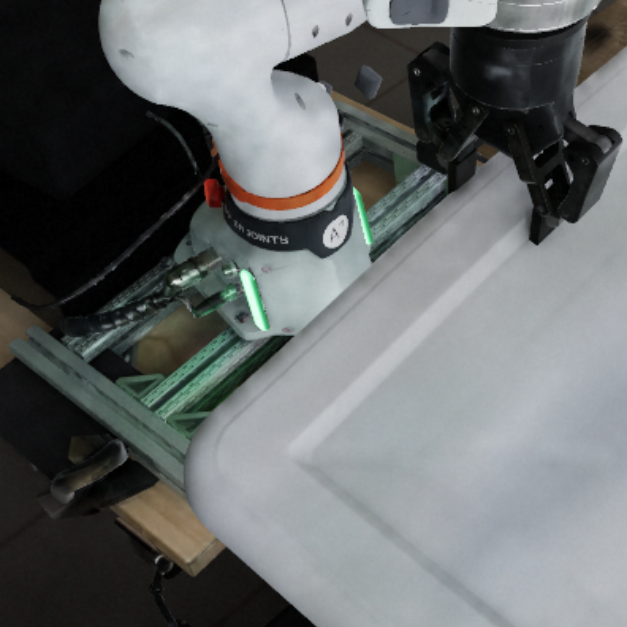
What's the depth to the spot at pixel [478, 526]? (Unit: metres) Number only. 0.577
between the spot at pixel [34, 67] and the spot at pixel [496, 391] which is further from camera spot at pixel [34, 67]
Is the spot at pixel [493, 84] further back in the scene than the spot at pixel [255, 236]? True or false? False.
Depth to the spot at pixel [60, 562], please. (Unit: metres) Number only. 1.838
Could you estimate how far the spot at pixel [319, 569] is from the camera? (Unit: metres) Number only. 0.552
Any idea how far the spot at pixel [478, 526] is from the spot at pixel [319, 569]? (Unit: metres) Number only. 0.093
